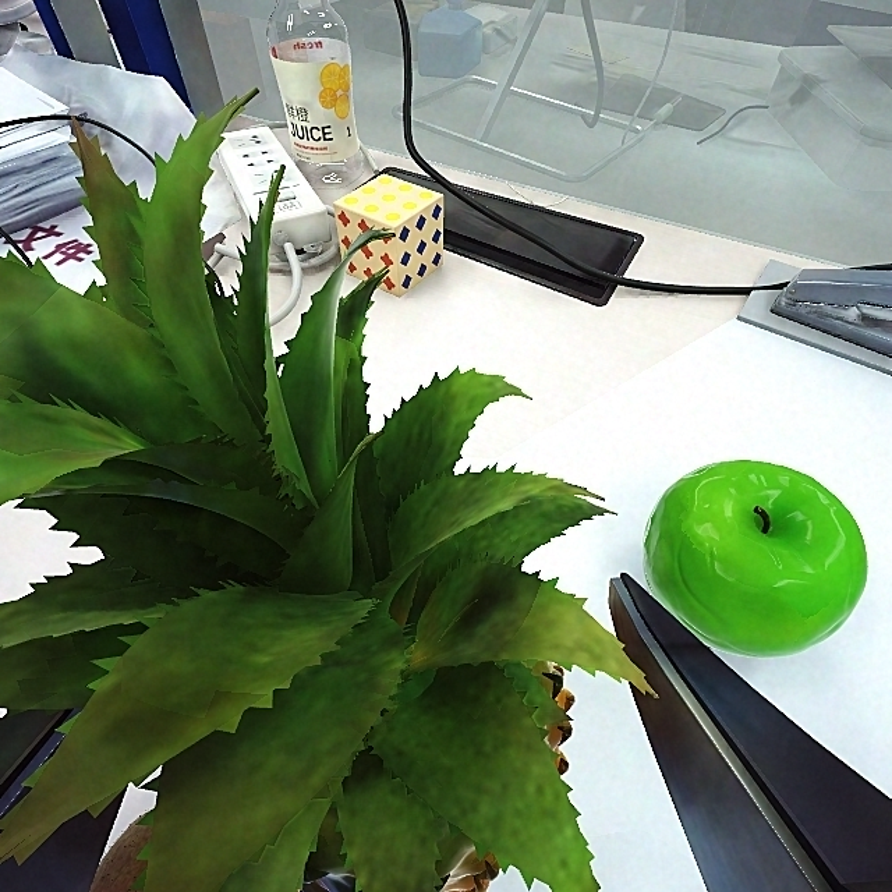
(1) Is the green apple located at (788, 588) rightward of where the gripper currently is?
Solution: Yep
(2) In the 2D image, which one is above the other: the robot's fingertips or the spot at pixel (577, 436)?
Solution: The spot at pixel (577, 436)
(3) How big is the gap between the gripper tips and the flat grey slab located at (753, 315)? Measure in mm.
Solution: About 385mm
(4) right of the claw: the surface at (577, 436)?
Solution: Yep
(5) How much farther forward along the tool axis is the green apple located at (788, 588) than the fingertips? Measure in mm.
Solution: About 51mm
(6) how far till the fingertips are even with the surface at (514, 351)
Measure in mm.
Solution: About 267mm
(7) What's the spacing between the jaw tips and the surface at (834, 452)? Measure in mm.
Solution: About 316mm
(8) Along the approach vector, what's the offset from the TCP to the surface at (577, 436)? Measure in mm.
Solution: About 193mm
